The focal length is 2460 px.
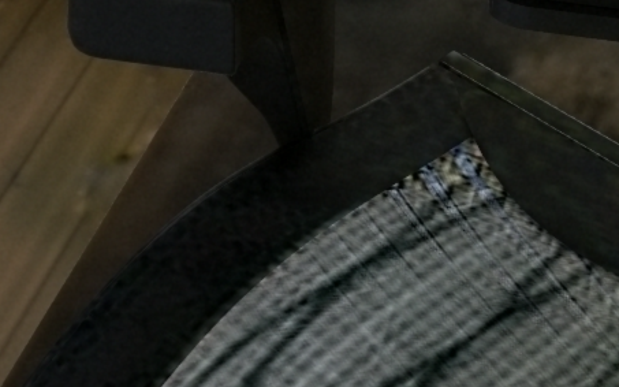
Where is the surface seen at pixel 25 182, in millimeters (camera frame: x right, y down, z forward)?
(-181, -7, 1585)

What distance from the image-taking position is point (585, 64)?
0.441 metres

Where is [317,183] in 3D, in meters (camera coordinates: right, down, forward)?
(0.001, -0.001, 0.370)

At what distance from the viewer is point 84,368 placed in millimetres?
344

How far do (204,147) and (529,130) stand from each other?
0.063 metres

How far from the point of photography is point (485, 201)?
0.375 m

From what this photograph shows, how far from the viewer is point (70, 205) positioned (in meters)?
1.567

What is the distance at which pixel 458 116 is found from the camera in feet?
1.289

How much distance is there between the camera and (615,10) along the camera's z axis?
11.22 inches

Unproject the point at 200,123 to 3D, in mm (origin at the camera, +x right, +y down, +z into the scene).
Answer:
(-19, -12, 431)

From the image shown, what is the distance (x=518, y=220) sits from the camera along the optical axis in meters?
0.373

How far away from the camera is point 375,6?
1.496ft

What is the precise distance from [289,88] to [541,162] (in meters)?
0.051

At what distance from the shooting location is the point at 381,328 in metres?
0.349

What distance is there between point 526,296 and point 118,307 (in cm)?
6.0
